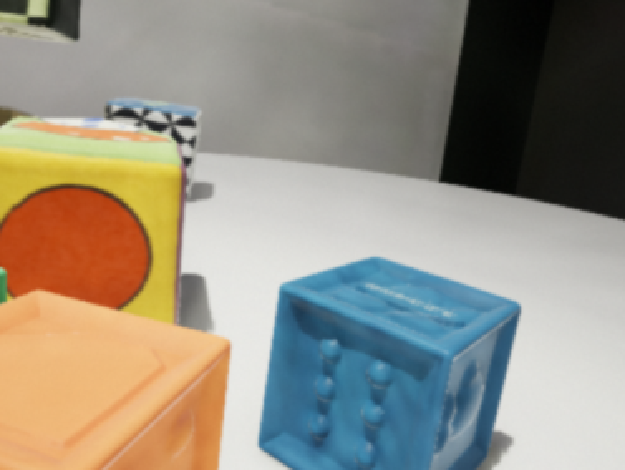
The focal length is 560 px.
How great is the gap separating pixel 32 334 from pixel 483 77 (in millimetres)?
1149

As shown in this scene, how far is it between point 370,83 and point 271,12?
0.23 m

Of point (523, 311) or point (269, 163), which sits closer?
point (523, 311)

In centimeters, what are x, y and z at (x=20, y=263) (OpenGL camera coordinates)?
(-10.6, -1.0, -20.1)

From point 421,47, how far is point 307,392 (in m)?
1.02

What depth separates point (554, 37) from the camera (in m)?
1.11

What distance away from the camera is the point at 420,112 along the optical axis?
3.636 feet

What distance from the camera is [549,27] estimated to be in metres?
1.13

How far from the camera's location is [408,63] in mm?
1072

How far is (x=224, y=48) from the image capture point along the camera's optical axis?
955 millimetres

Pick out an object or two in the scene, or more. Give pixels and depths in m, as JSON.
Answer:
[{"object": "blue cube", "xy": [408, 399], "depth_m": 0.144}]

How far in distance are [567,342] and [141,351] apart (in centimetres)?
24.4

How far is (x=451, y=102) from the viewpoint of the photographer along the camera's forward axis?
1.12m

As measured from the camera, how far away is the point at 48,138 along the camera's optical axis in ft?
0.66

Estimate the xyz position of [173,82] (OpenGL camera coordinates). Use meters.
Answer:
(-0.240, 0.264, -0.944)

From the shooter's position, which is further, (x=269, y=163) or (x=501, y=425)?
(x=269, y=163)

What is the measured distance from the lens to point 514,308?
0.17m

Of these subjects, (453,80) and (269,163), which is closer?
(269,163)
